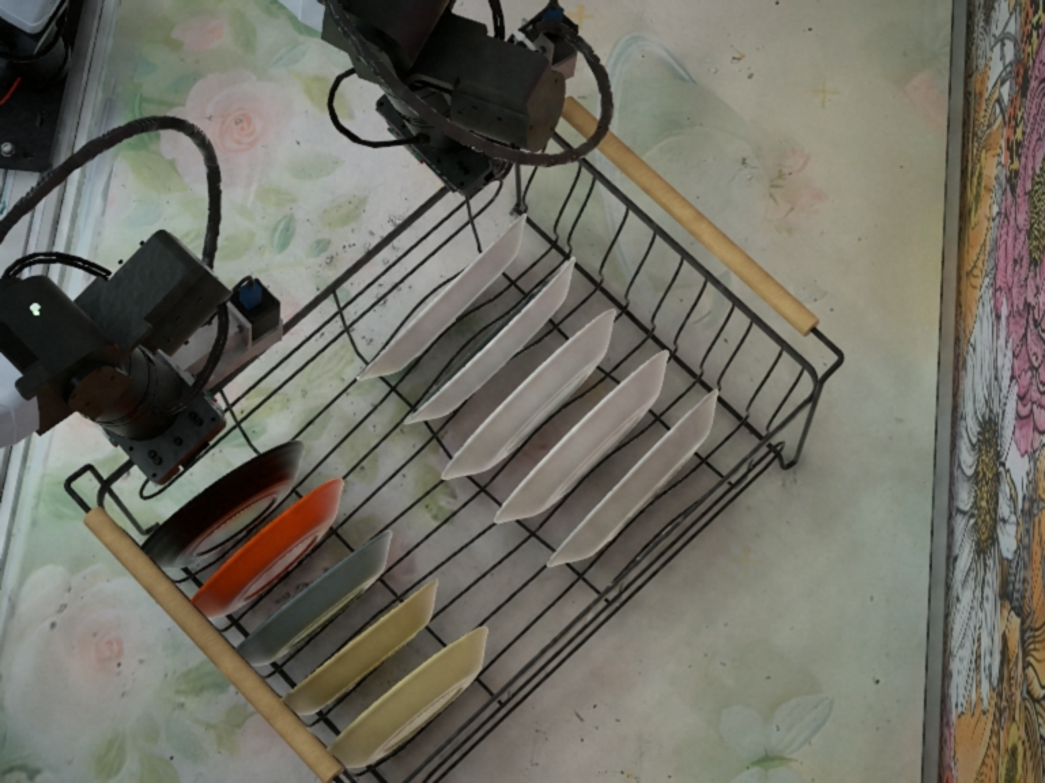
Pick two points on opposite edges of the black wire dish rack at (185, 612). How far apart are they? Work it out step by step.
True size ≈ 46.6 cm
Opposite edges: (214, 664), (711, 221)
Size in pixels = √((711 - 214)² + (664 - 221)²) = 666 px
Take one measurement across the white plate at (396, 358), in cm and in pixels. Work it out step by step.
True size ≈ 15.3 cm
Opposite edges: (377, 376), (522, 231)
Size in pixels = √((522 - 377)² + (376 - 231)²) = 205 px
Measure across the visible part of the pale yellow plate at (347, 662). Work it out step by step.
True size ≈ 12.6 cm
Opposite edges: (294, 709), (435, 598)
Size in pixels = √((435 - 294)² + (709 - 598)²) = 179 px
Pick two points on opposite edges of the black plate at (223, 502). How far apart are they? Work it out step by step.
True size ≈ 13.5 cm
Opposite edges: (155, 562), (304, 450)
Size in pixels = √((304 - 155)² + (562 - 450)²) = 186 px
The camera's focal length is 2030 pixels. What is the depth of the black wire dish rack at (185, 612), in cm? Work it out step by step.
Distance from the camera = focal length · true size / size in pixels = 2030 · 46.6 / 666 = 142.0 cm
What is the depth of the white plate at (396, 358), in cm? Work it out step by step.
Distance from the camera = focal length · true size / size in pixels = 2030 · 15.3 / 205 = 151.5 cm
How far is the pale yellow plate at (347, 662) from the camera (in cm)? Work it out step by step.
Distance from the camera = focal length · true size / size in pixels = 2030 · 12.6 / 179 = 142.9 cm
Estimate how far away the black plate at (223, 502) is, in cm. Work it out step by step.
Distance from the camera = focal length · true size / size in pixels = 2030 · 13.5 / 186 = 147.3 cm
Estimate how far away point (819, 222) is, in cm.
165.4
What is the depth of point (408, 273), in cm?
158.5
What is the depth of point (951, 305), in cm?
163.8
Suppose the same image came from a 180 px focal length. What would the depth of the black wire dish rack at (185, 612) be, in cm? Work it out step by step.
Distance from the camera = focal length · true size / size in pixels = 180 · 46.6 / 666 = 12.6 cm
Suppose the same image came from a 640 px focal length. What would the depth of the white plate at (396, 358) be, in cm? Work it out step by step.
Distance from the camera = focal length · true size / size in pixels = 640 · 15.3 / 205 = 47.8 cm
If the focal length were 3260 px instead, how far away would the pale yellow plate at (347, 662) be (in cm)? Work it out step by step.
Distance from the camera = focal length · true size / size in pixels = 3260 · 12.6 / 179 = 229.5 cm
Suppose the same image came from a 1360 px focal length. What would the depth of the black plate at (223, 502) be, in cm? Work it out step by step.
Distance from the camera = focal length · true size / size in pixels = 1360 · 13.5 / 186 = 98.7 cm
